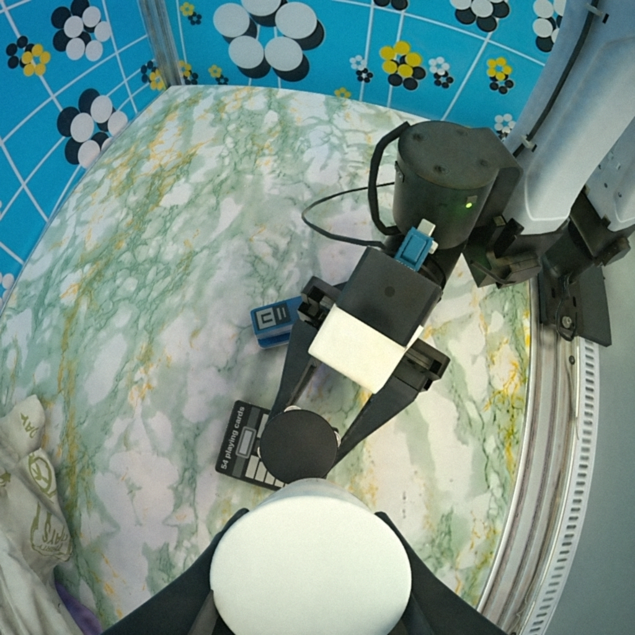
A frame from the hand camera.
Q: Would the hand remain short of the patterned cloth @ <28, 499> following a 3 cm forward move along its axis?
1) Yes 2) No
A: 1) Yes
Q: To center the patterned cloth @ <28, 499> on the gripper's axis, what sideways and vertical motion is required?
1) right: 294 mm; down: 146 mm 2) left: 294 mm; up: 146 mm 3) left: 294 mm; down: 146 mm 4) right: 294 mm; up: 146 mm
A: 3) left: 294 mm; down: 146 mm
